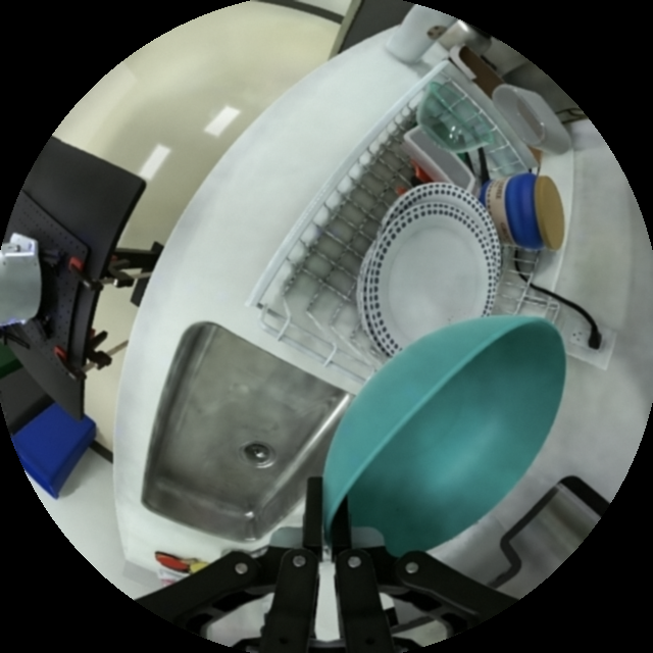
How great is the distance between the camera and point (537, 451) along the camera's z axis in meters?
0.104

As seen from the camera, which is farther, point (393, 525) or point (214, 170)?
point (214, 170)

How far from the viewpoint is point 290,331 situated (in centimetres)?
37.4

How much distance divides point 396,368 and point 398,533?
5.47 inches

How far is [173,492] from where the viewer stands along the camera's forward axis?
0.546 meters

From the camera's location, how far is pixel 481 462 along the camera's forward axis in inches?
5.51

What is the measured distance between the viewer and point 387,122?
0.637ft

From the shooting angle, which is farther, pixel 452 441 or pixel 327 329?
pixel 327 329

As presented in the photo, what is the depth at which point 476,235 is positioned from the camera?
30.9cm

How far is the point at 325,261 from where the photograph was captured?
35.8 cm

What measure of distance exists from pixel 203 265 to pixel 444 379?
0.362 m

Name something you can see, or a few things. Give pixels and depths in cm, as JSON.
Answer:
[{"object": "white dish rack", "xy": [260, 323], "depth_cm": 17.6}, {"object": "teal bowl", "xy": [402, 468], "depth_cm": 15.2}]

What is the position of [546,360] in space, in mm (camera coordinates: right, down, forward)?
(139, 22, 97)

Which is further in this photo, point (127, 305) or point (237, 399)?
point (127, 305)

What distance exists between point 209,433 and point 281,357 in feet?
1.263

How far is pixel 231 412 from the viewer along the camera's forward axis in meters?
0.538

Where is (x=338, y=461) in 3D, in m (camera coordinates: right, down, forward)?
(0.004, 0.049, 0.073)

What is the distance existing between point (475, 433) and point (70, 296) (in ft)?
2.118
